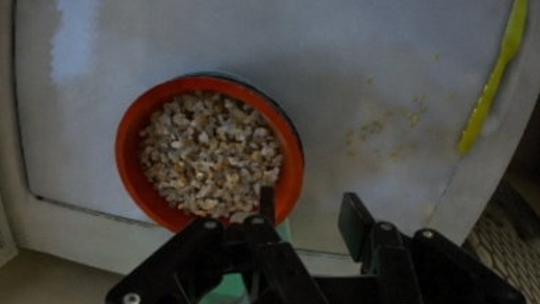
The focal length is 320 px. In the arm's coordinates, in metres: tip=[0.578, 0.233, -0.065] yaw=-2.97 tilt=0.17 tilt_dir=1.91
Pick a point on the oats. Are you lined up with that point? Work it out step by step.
Oats: pixel (205, 130)
Going straight down, the gripper lands at: (301, 184)
Offset right in the picture: about -0.061 m
Offset up in the picture: about 0.024 m
Picture right, in the arm's axes = (cos(yaw), sin(yaw)) = (cos(-2.97), sin(-2.97)) = (-0.985, -0.171)
Picture up, in the arm's axes = (-sin(yaw), cos(yaw)) = (0.171, -0.985)
Move = offset right * picture right + offset up * picture up = -0.061 * (-0.985, -0.171) + 0.024 * (0.171, -0.985) = (0.064, -0.013) m
Target = tip + move = (0.578, 0.233) + (0.064, -0.013) = (0.642, 0.220) m
Distance to move = sqrt(0.064^2 + (-0.013)^2) = 0.065 m
Lined up (within 0.02 m)? 0.065 >= 0.02, so no
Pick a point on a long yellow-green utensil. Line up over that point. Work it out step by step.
Long yellow-green utensil: pixel (490, 89)
Going straight down, the gripper lands at: (301, 184)
Offset right in the picture: about 0.183 m
Offset up in the picture: about 0.065 m
Picture right, in the arm's axes = (cos(yaw), sin(yaw)) = (cos(-2.97), sin(-2.97)) = (-0.985, -0.171)
Picture up, in the arm's axes = (-sin(yaw), cos(yaw)) = (0.171, -0.985)
Move = offset right * picture right + offset up * picture up = 0.183 * (-0.985, -0.171) + 0.065 * (0.171, -0.985) = (-0.169, -0.095) m
Target = tip + move = (0.578, 0.233) + (-0.169, -0.095) = (0.409, 0.138) m
Distance to move = sqrt((-0.169)^2 + (-0.095)^2) = 0.194 m
Lined up to begin with (within 0.02 m)? 0.194 >= 0.02, so no
